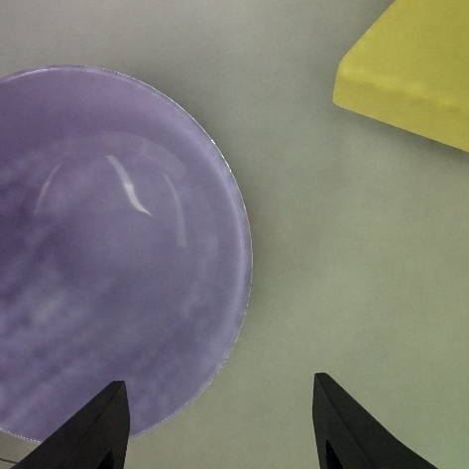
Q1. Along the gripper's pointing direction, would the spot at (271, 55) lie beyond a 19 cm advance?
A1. nope

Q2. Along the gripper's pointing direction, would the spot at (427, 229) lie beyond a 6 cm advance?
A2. yep

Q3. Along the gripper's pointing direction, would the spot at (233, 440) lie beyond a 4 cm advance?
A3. yep

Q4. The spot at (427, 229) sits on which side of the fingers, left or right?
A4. right

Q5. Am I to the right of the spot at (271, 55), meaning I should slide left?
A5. nope

